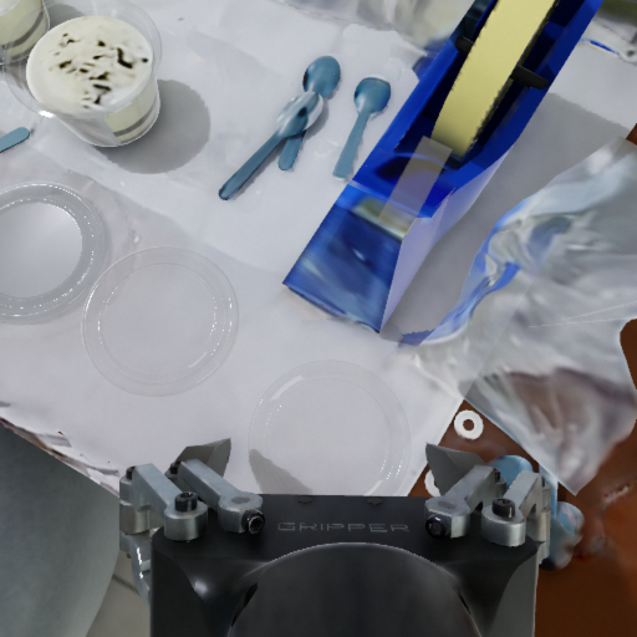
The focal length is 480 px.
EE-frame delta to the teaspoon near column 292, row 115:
left: 1.8 centimetres, up: 17.5 centimetres, forward: 5.1 centimetres
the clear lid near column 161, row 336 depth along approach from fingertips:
1.7 centimetres
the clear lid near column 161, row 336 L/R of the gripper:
left
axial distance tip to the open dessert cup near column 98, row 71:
2.2 centimetres
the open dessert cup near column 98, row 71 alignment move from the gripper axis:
left: 11.6 centimetres, up: 18.5 centimetres
